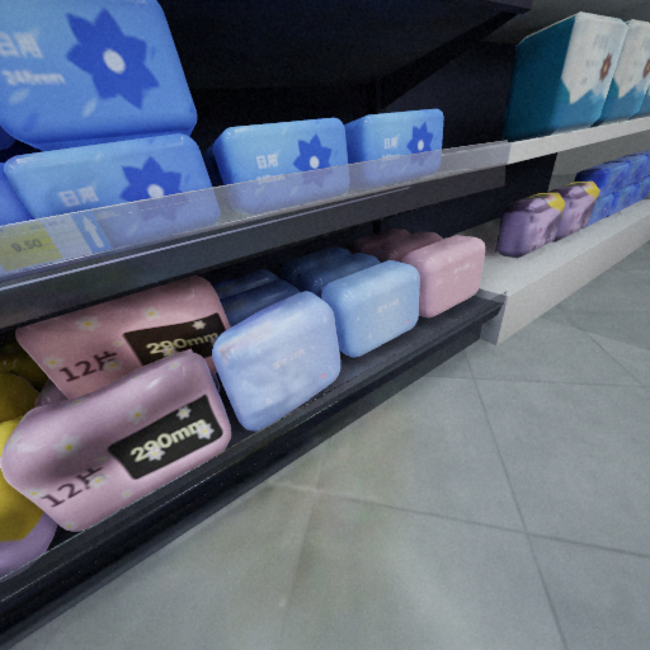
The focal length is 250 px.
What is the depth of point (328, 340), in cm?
40.5
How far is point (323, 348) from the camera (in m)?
0.404
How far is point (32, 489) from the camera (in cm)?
25.0
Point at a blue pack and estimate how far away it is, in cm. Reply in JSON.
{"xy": [307, 150], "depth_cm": 32.7}
